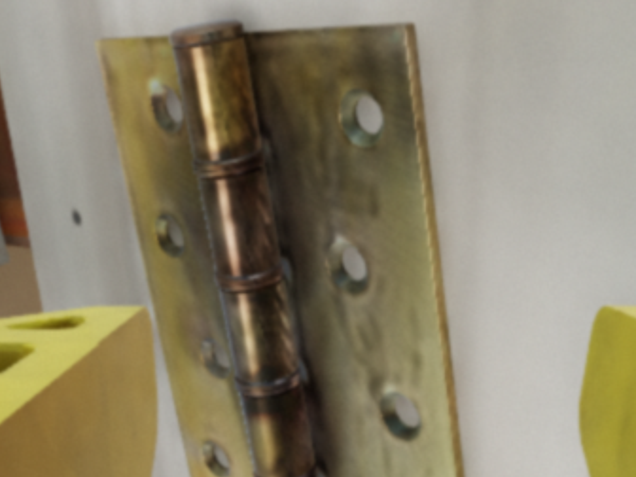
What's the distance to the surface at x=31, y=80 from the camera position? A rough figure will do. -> 9 inches, roughly.
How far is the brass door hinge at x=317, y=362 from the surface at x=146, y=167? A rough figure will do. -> Approximately 2 inches.
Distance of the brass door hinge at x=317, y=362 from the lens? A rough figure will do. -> I'd say 7 inches.
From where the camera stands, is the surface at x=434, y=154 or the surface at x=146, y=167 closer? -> Looks like the surface at x=434, y=154.
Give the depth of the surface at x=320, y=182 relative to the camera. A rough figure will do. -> Looks like 7 inches.
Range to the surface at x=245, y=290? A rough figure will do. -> The surface at x=245, y=290 sits about 7 inches away.
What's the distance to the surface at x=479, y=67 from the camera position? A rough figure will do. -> Close to 6 inches.
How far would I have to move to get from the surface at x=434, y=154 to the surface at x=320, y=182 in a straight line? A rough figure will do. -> Around 1 inch.
